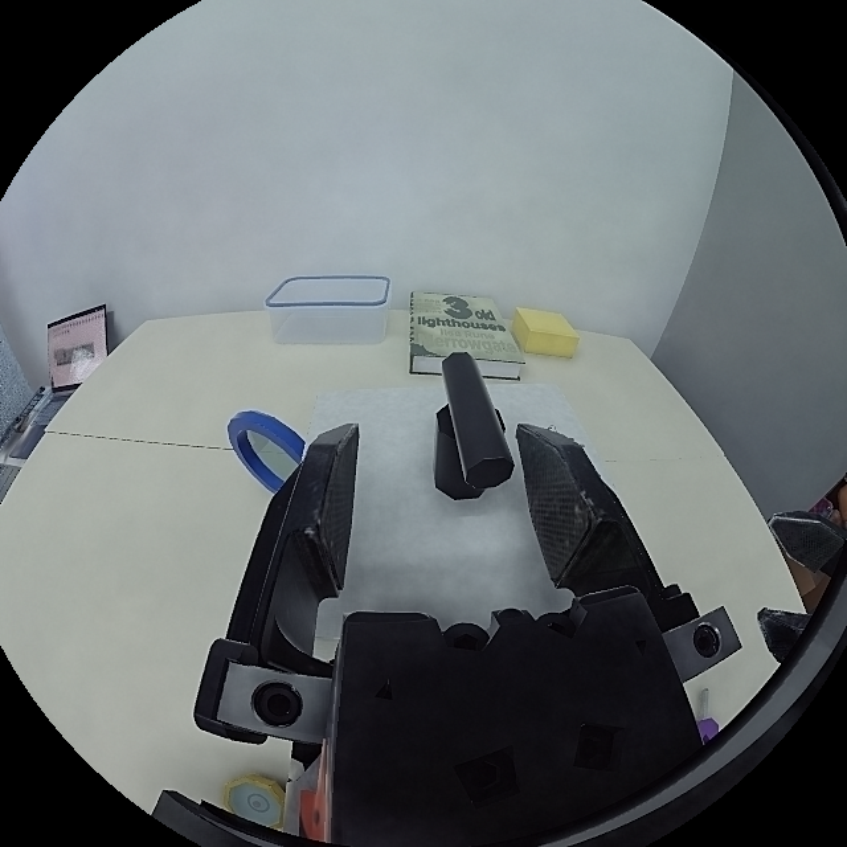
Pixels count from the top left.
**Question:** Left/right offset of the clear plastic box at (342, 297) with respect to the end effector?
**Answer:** Seen from the wrist camera, the clear plastic box at (342, 297) is offset from the fingertips by 11.9 cm to the left.

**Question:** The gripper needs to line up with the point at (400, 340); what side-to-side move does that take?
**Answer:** The horizontal offset in the image from the tool tip to the point at (400, 340) is 2.9 cm to the left.

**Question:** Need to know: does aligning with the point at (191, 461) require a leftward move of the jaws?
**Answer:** yes

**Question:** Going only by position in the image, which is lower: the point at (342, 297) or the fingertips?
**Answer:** The fingertips are lower in the image.

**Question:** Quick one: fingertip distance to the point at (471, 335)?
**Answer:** Measured at the fingertips, my distance to the point at (471, 335) is 42.0 cm.

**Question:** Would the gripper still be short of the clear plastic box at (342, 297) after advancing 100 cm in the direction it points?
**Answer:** no

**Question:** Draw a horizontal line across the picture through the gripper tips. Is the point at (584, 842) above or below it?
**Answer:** The point at (584, 842) appears below the gripper tips in the picture.

